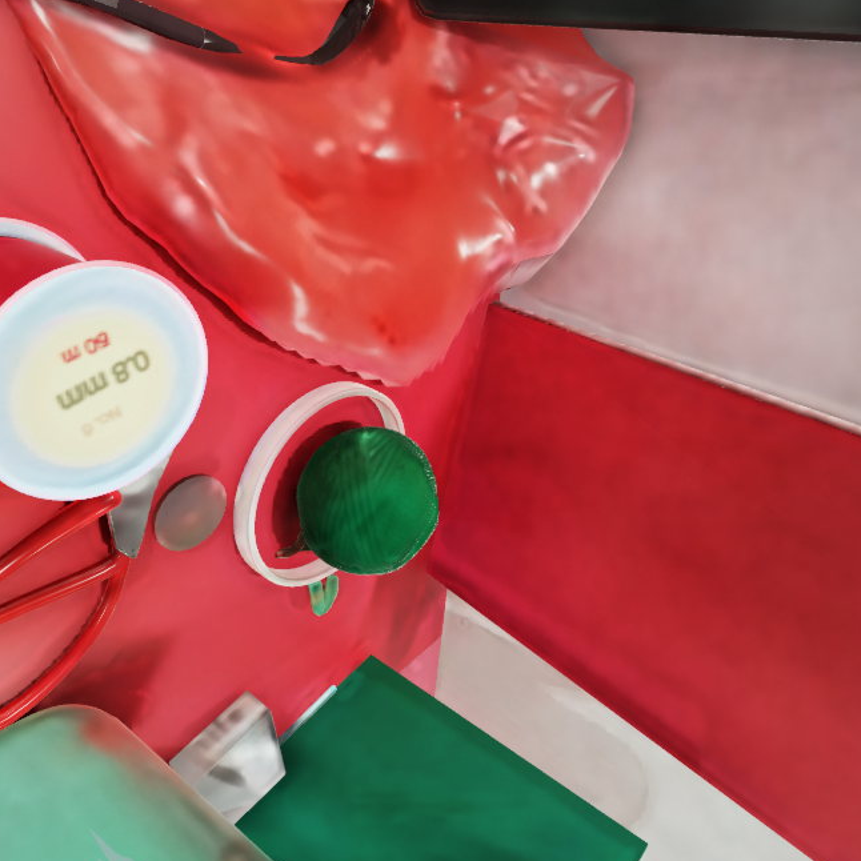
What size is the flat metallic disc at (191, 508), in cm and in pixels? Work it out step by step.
Real size ~ 2.7 cm
Endpoints: (158, 542), (219, 481)
Size in the image = sqrt((219 - 158)**2 + (542 - 481)**2) = 86 px
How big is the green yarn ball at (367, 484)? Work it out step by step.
Real size ~ 5.5 cm
Endpoints: (349, 572), (380, 426)
Size in the image = sqrt((380 - 349)**2 + (572 - 426)**2) = 149 px
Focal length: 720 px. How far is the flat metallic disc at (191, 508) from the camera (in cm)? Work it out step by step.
Distance = focal length * real size / size in the image = 720 * 2.7 / 86 = 22.6 cm
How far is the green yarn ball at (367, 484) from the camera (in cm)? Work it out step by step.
Distance = focal length * real size / size in the image = 720 * 5.5 / 149 = 26.6 cm
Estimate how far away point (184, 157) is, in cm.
17.8
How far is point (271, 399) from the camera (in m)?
0.25
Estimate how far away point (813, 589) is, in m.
0.26
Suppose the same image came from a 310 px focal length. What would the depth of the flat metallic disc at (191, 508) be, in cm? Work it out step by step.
Distance = focal length * real size / size in the image = 310 * 2.7 / 86 = 9.7 cm
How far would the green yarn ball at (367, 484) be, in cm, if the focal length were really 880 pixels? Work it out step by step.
Distance = focal length * real size / size in the image = 880 * 5.5 / 149 = 32.5 cm
